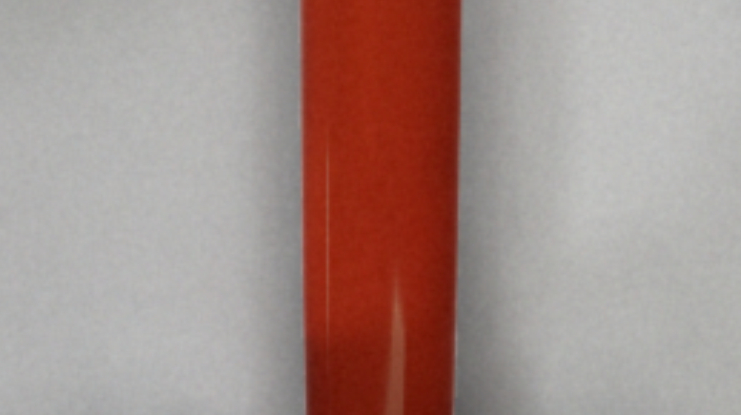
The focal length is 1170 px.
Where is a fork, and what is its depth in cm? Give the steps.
Position in the image: (413, 15)
Endpoints: (303, 374), (454, 374)
Size in the image = 454 - 303 = 151 px
Physical size ≈ 1.5 cm
Distance from the camera = focal length × physical size / size in the image = 1170 × 1.5 / 151 = 11.6 cm
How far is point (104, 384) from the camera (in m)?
0.126
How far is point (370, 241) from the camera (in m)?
0.115
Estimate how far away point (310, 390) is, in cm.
11.6
